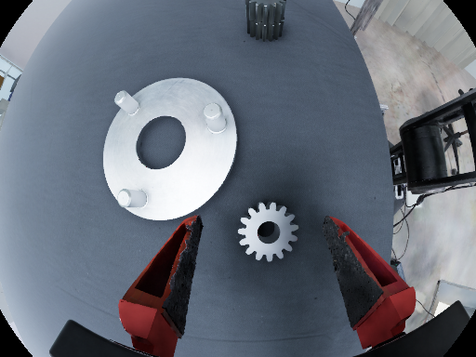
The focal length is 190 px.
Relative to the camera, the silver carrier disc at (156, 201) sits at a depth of 14.7 cm.
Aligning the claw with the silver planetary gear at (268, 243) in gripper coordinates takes 0.5 cm right and 2.2 cm down.
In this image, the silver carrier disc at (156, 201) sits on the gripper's left.
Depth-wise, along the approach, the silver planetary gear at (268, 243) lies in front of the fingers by 1.1 cm.
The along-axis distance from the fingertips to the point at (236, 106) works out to 9.0 cm.
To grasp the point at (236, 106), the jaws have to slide left.
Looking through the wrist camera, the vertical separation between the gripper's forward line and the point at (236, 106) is 6.3 cm up.
